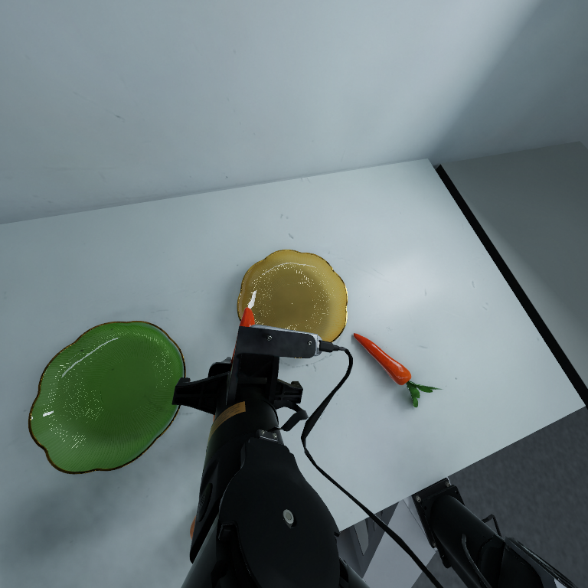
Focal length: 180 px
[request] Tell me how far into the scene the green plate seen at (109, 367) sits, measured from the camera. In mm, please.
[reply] 366mm
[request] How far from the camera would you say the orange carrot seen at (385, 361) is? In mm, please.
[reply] 393mm
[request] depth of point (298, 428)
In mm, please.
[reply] 369mm
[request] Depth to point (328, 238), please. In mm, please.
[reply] 505mm
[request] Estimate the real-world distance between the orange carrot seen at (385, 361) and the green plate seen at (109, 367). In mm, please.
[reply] 567mm
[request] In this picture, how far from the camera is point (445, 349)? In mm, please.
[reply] 444mm
